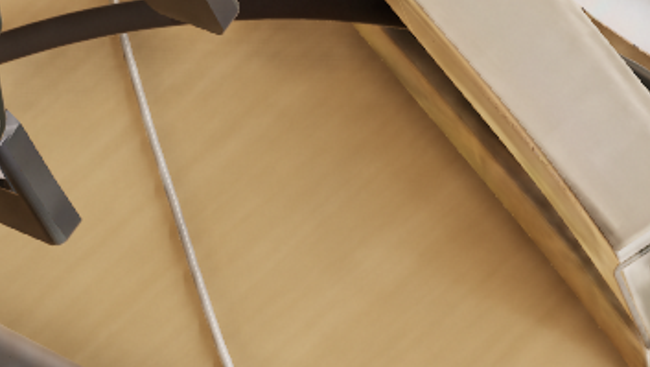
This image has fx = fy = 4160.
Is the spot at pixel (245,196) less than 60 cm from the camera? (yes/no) No
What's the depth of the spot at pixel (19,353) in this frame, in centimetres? 91.6 cm
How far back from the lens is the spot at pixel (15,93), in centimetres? 99.5 cm
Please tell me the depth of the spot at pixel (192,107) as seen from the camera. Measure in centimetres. 97.5 cm
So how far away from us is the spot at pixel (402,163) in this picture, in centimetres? 94.6 cm
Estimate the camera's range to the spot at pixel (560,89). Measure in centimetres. 89.0 cm
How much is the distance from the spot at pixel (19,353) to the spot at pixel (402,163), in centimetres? 10.0 cm
